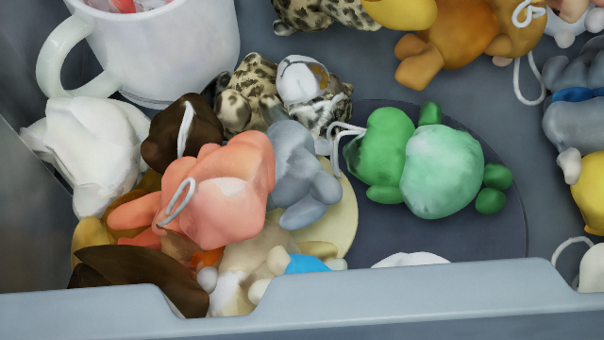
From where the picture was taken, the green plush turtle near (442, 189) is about 46.5 cm away.
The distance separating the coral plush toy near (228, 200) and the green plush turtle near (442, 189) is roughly 10.3 cm.
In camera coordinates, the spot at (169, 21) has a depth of 44.9 cm.
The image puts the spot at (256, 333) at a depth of 30.8 cm.
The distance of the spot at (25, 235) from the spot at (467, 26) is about 22.3 cm.
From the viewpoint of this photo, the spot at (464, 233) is 47.9 cm away.
